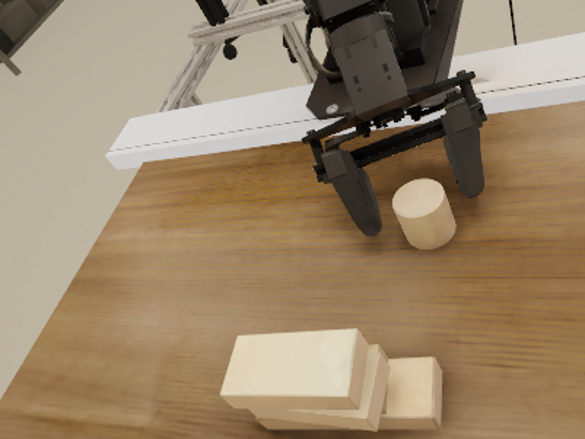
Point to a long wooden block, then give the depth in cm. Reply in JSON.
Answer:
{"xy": [422, 379], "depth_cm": 24.9}

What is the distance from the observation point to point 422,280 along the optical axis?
0.303 metres

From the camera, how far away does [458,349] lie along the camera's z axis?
0.267 meters

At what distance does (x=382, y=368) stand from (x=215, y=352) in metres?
0.133

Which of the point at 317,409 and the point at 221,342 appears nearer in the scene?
the point at 317,409

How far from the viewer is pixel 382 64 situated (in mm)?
278

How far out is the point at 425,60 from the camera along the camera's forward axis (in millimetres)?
447

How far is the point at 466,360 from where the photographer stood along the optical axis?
261 mm

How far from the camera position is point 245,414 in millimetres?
297

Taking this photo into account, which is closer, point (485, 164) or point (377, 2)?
point (377, 2)

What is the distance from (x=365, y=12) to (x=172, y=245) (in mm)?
224

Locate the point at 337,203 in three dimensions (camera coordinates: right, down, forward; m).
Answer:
(0.031, -0.011, 0.374)

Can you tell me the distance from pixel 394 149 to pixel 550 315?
0.397ft

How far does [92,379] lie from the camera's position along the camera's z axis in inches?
14.43

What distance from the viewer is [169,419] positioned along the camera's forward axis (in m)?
0.318

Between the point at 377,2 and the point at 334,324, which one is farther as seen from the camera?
the point at 334,324

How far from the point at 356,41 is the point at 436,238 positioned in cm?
11.5

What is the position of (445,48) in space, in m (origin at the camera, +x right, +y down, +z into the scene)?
(0.127, -0.141, 0.455)

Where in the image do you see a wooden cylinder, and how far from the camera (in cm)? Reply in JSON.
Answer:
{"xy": [416, 199], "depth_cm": 30.3}
